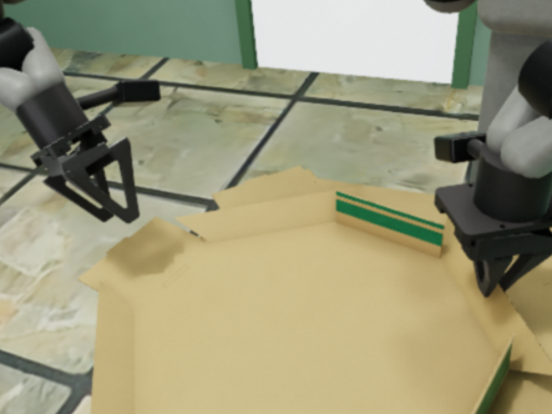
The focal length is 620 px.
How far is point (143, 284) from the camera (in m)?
0.64
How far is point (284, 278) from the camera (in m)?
0.62
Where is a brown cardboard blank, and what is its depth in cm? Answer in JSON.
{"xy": [261, 341], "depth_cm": 56.4}
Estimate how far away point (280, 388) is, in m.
0.52
